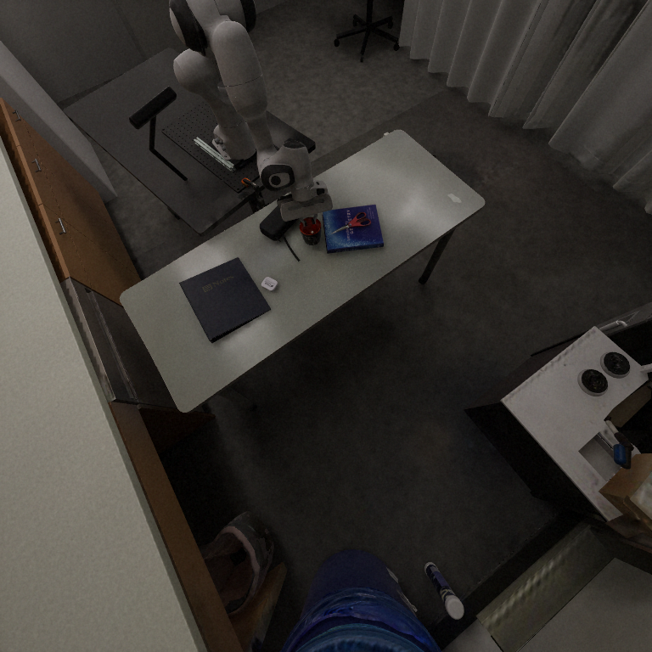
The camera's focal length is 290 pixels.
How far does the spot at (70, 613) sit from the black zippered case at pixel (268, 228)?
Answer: Best guess: 130 cm.
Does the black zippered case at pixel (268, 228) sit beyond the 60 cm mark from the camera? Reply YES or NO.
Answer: YES
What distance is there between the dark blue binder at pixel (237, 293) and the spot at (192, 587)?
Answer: Best guess: 93 cm.
